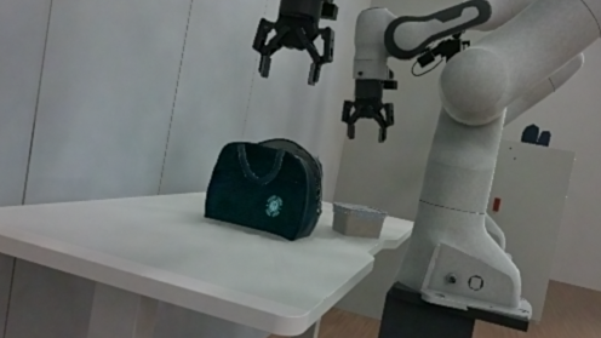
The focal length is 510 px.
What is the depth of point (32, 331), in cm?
99.0
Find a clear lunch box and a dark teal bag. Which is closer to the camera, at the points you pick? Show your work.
Clear lunch box: at (351, 228), depth: about 121.2 cm
Dark teal bag: at (278, 187), depth: about 104.8 cm
Compare the depths: 104.8 < 121.2
Closer: dark teal bag
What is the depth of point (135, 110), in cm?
115.1
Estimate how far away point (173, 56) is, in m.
1.25
